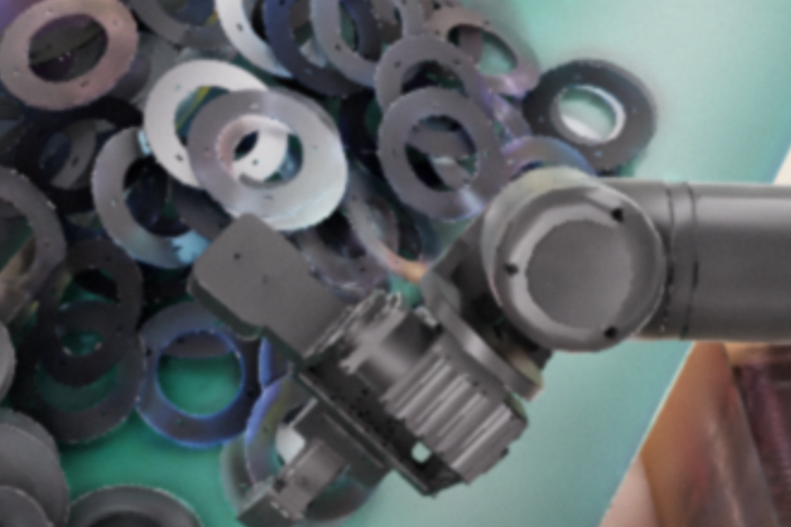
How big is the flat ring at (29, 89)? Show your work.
Physical size ≈ 9.6 cm
Edge pixels: (2, 81), (131, 17)
Size in pixels = √((131 - 2)² + (81 - 17)²) = 144 px
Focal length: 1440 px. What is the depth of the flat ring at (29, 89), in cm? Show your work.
Depth = focal length · physical size / size in pixels = 1440 · 9.6 / 144 = 96.0 cm
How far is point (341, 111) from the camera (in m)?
1.00
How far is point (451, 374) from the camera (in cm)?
66.9
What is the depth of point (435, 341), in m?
0.67
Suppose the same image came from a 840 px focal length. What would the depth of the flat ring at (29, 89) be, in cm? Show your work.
Depth = focal length · physical size / size in pixels = 840 · 9.6 / 144 = 56.0 cm
